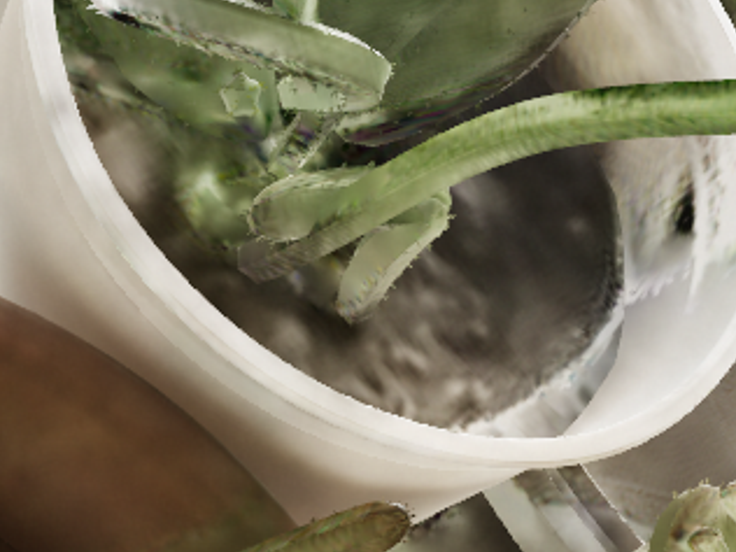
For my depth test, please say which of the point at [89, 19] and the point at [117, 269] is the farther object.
the point at [89, 19]
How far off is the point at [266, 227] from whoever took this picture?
approximately 0.293 m
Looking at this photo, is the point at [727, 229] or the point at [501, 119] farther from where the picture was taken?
the point at [727, 229]
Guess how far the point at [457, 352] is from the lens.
approximately 0.328 m
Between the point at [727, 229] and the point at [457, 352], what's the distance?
approximately 0.051 m
